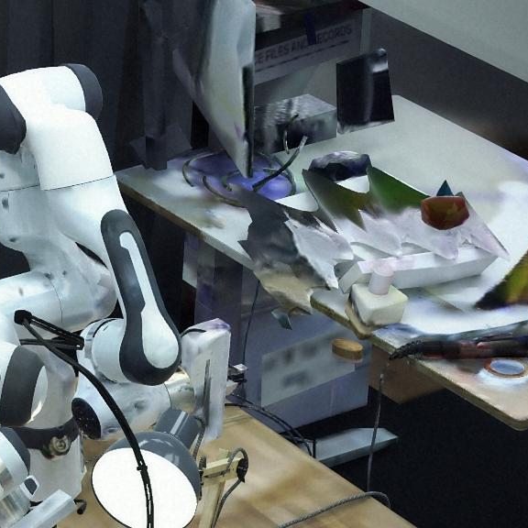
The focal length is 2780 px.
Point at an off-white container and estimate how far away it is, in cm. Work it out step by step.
Pixel: (379, 310)
Opposite edges: (347, 316), (396, 289)
Apparent size = √((396 - 347)² + (316 - 289)²) = 56 px
True size ≈ 9.9 cm
Distance from the camera = focal length · true size / apparent size = 2780 · 9.9 / 56 = 491.5 cm
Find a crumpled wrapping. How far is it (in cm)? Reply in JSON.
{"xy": [303, 243], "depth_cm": 498.6}
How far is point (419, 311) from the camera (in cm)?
490.9
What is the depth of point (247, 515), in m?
4.410
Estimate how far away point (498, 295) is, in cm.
497.7
